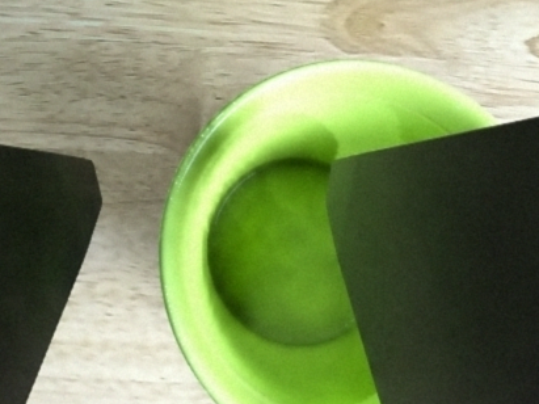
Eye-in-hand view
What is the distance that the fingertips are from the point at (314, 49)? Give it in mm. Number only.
135

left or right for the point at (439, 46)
right

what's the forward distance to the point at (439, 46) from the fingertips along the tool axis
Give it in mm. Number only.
128

